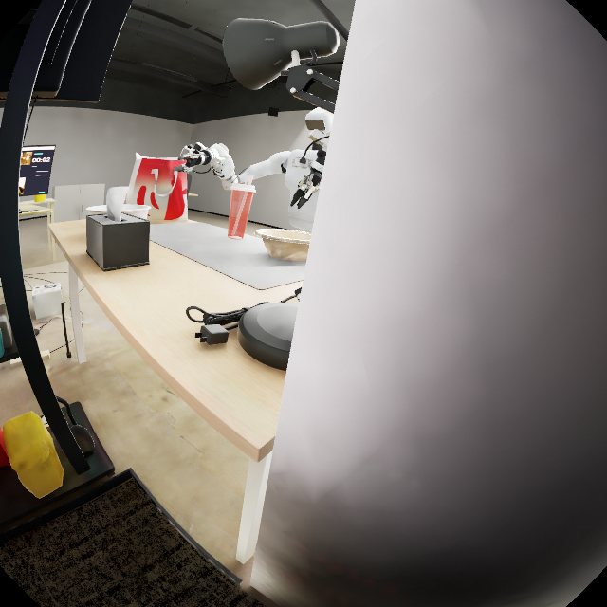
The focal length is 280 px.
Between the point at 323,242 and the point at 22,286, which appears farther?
the point at 22,286

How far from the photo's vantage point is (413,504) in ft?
0.463

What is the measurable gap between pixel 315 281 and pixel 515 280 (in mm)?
100

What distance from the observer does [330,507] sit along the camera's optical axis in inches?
7.34

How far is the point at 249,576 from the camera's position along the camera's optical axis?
499 mm

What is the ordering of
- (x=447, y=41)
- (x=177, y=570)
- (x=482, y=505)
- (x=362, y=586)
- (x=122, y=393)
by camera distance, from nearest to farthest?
(x=447, y=41)
(x=482, y=505)
(x=362, y=586)
(x=177, y=570)
(x=122, y=393)

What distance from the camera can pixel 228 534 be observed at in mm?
618

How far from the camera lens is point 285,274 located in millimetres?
620

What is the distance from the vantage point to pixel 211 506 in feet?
2.285

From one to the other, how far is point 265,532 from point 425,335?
13.38 inches

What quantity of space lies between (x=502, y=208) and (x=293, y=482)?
24.2cm

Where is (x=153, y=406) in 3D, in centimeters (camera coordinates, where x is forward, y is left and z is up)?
(104.4, 66.7, -45.6)

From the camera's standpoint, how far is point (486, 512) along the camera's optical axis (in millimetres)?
111

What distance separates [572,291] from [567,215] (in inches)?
1.24

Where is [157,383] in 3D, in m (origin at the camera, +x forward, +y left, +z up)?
(1.184, 0.711, -0.392)

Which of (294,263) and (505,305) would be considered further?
(294,263)

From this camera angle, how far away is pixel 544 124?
6.6cm

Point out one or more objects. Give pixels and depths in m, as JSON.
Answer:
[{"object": "grey desk mat", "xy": [250, 268], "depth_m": 0.616}, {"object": "bundled power cable", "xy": [214, 332], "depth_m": 0.299}, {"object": "tissue sheet", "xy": [113, 210], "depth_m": 0.484}, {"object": "black tissue box", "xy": [119, 246], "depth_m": 0.461}, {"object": "beige disposable bowl", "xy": [285, 239], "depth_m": 0.689}, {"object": "red drink cup", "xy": [235, 233], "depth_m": 0.904}]
